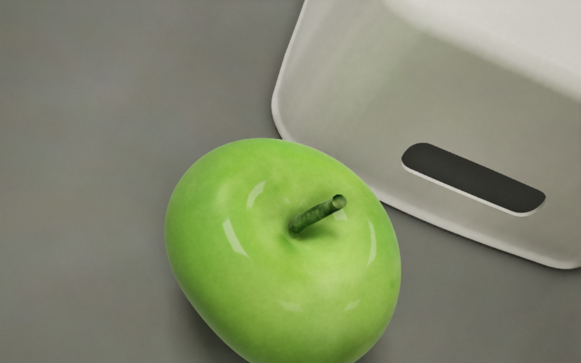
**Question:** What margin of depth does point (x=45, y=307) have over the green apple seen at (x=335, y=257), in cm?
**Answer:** 3.4

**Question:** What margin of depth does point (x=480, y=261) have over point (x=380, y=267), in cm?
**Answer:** 10.9

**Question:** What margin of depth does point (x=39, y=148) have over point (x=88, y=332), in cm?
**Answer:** 3.3

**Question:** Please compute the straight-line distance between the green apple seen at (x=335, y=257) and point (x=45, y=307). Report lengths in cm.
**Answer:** 10.6

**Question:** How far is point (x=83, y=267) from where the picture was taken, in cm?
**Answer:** 19.3

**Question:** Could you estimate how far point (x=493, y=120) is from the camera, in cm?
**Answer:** 21.8

